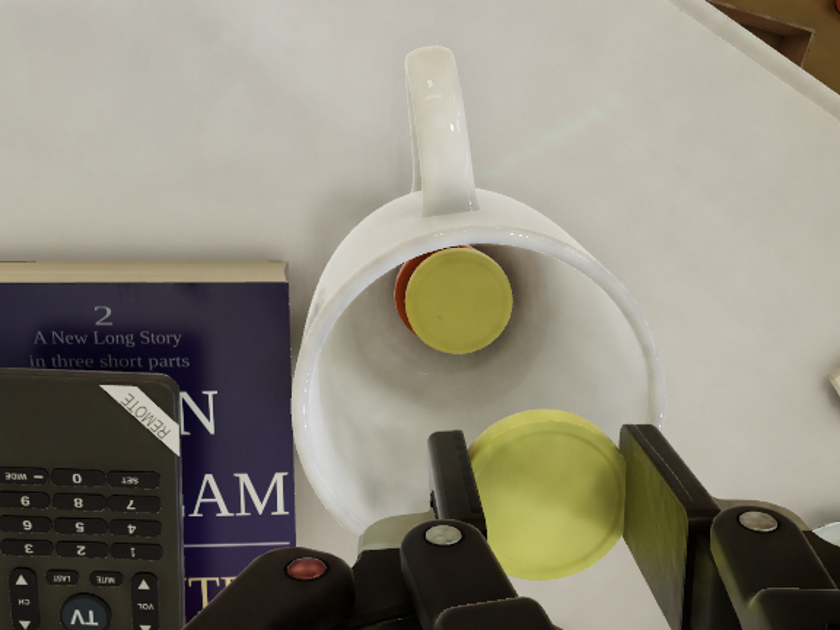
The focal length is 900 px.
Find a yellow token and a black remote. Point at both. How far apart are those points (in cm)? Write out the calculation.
Yellow token: at (460, 306), depth ≈ 27.5 cm
Black remote: at (115, 509), depth ≈ 24.8 cm
Difference across the image ≈ 11.2 cm
Depth difference = 27.5 - 24.8 = 2.7 cm
Total distance = sqrt(difference across the image^2 + depth difference^2) = sqrt(11.2^2 + 2.7^2) = 11.5 cm
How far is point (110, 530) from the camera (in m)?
0.250
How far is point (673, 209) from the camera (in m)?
0.287
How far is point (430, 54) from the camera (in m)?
0.204
